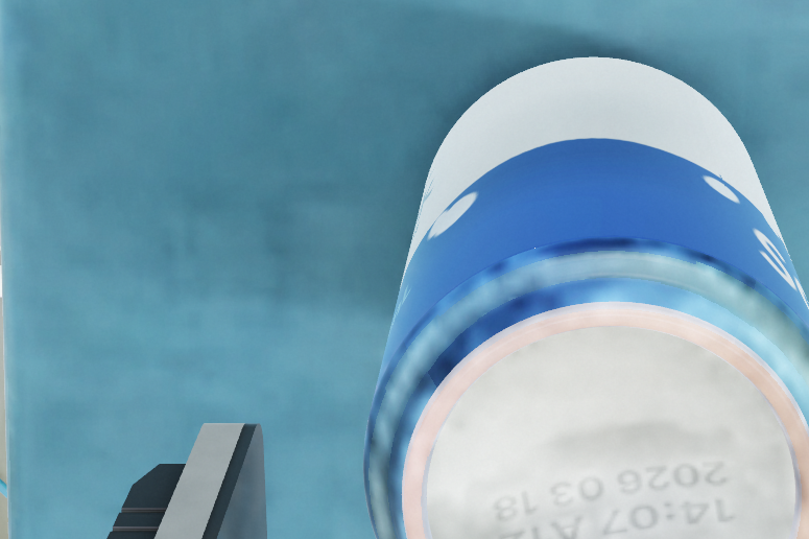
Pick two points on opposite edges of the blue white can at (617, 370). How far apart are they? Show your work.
Real span ≈ 6.1 cm
Edge pixels: (363, 472), (805, 295)
Span in the image = √((805 - 363)² + (472 - 295)²) = 476 px
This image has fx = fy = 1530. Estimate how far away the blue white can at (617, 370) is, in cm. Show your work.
Depth = focal length × real span / span in the image = 1530 × 6.1 / 476 = 19.6 cm
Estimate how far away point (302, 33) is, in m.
0.295
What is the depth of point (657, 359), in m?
0.189
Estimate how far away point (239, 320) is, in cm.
30.8
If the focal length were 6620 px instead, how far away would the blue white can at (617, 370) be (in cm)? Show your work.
Depth = focal length × real span / span in the image = 6620 × 6.1 / 476 = 84.8 cm
